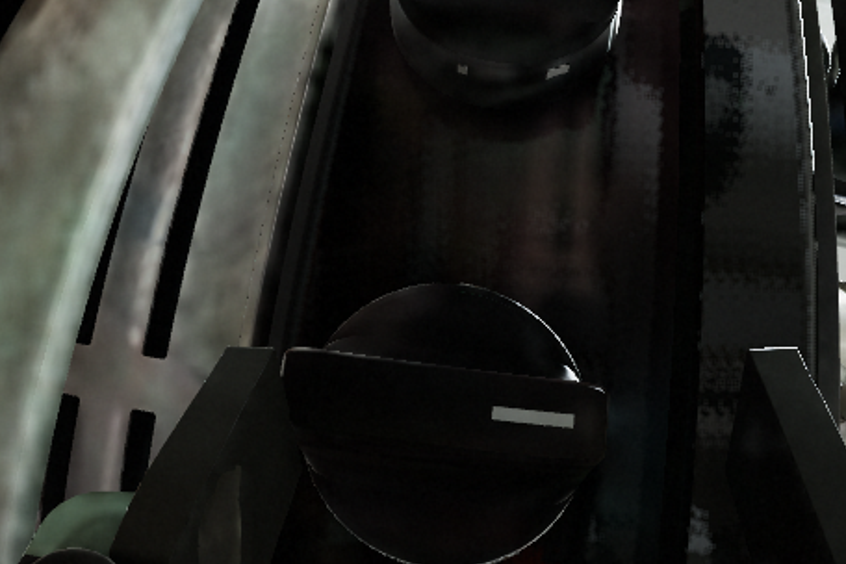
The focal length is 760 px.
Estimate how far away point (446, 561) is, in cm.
11.5
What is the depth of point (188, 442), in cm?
7.4
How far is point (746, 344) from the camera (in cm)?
13.7
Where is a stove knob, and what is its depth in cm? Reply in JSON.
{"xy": [392, 453], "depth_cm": 10.9}
